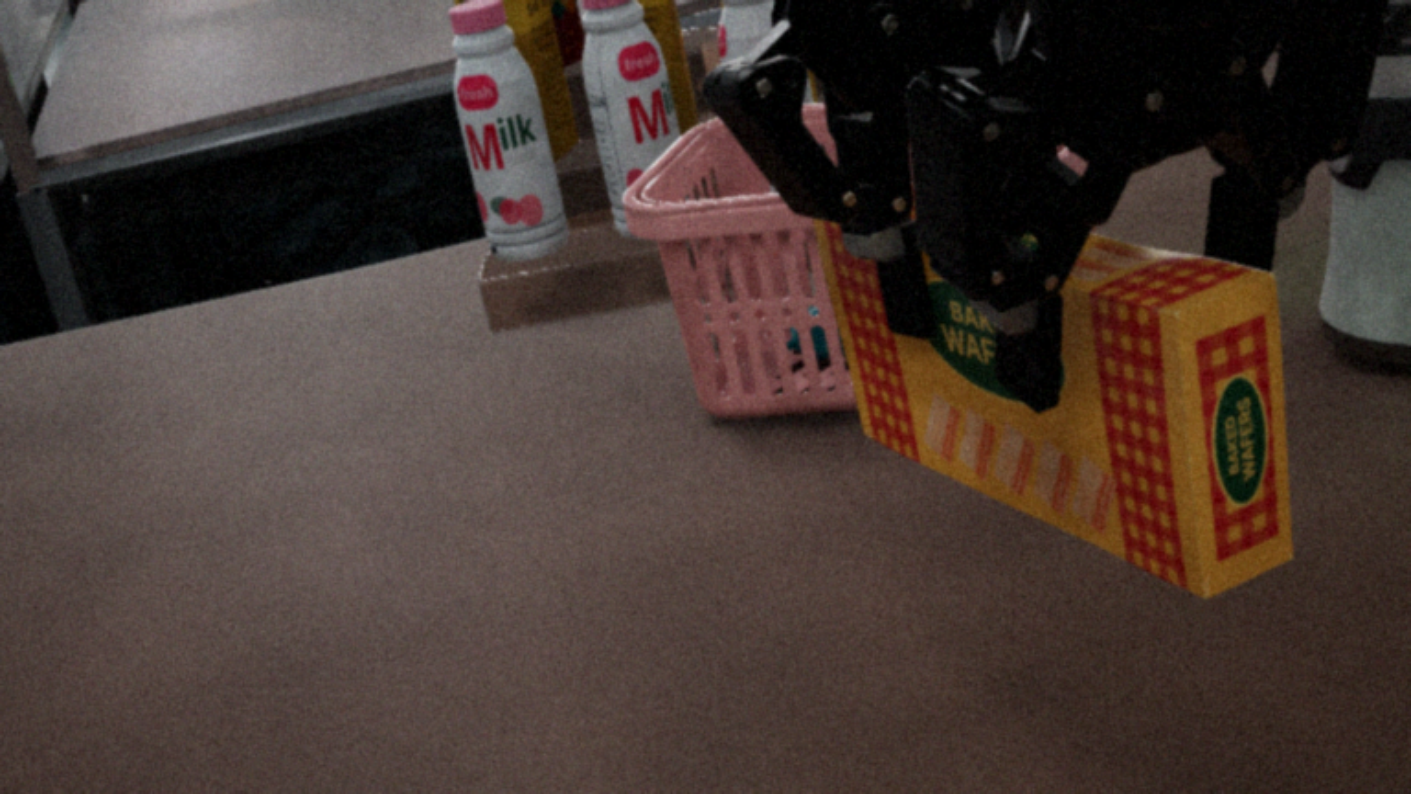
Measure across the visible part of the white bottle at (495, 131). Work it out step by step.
Physical size ≈ 6.0 cm
Edges: (463, 139), (543, 121)
Size in the image = sqrt((543 - 463)^2 + (139 - 121)^2) = 82 px
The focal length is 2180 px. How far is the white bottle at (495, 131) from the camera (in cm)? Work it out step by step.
Distance = focal length * physical size / size in the image = 2180 * 6.0 / 82 = 159.5 cm
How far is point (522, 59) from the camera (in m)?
1.592
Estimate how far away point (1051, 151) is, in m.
0.596
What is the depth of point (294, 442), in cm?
149.2
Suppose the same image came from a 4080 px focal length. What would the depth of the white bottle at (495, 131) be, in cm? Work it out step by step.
Distance = focal length * physical size / size in the image = 4080 * 6.0 / 82 = 298.5 cm
